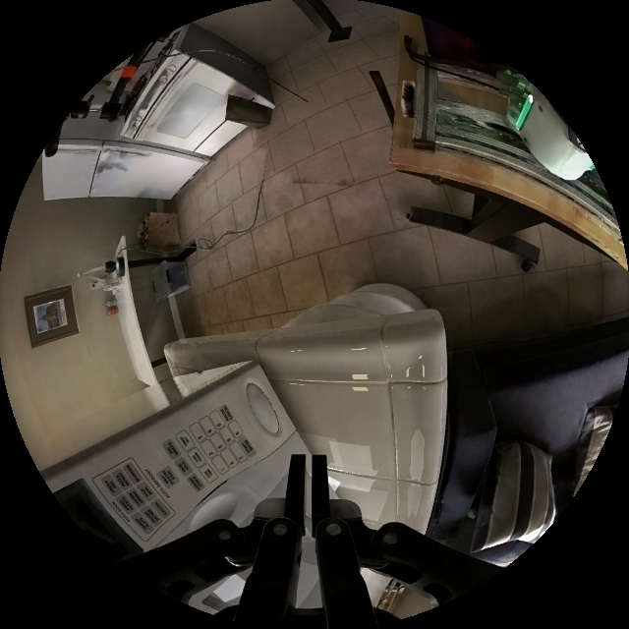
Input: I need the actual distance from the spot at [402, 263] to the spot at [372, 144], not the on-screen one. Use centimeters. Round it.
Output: 67 cm
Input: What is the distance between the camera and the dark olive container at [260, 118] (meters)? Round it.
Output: 1.04 m
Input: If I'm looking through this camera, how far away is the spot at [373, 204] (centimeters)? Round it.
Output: 99 cm
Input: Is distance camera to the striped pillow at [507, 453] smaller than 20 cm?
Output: no
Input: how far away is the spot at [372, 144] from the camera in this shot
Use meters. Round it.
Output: 0.89 m
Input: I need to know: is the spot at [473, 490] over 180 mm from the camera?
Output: yes
